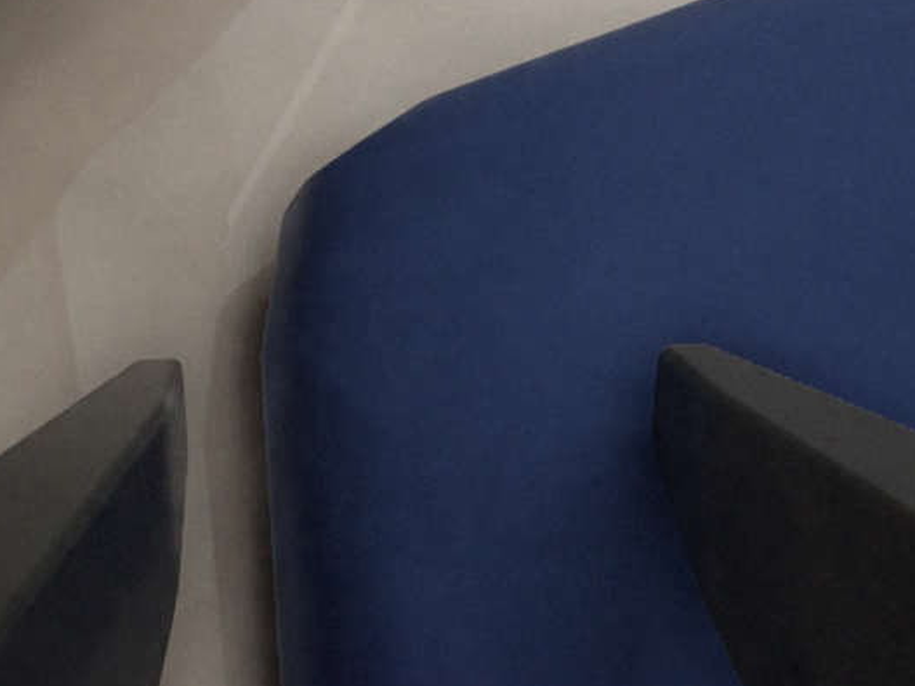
<question>to point at the spot at pixel [631, 184] how must the gripper move in left right and up down</question>
<answer>Right 2.4 cm and up 1.5 cm</answer>
<question>Advance the TCP 0.9 cm along its approach direction: would it remain short of the spot at pixel [631, 184]? Yes or no?</question>
<answer>Yes</answer>
